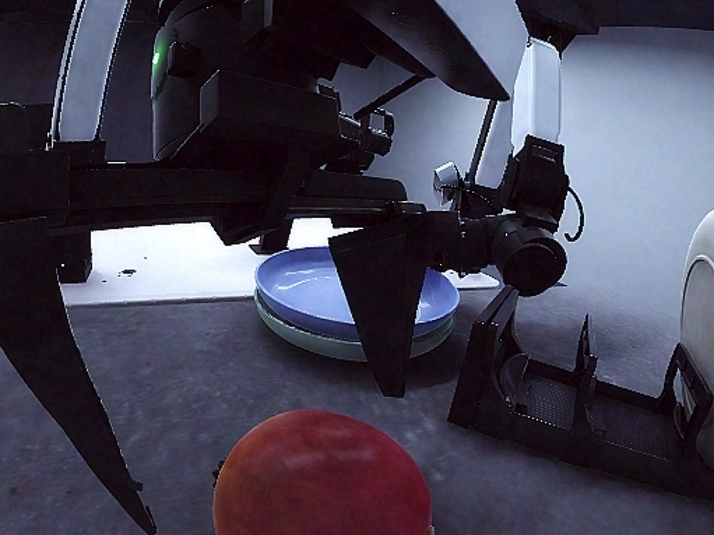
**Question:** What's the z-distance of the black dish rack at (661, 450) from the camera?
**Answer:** about 19.4cm

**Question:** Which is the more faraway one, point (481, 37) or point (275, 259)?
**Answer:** point (275, 259)

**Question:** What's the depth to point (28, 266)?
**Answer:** about 5.3cm

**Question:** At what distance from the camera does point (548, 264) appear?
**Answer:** about 33.9cm

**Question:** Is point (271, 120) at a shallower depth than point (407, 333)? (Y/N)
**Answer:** Y

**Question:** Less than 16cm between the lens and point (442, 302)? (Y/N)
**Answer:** N

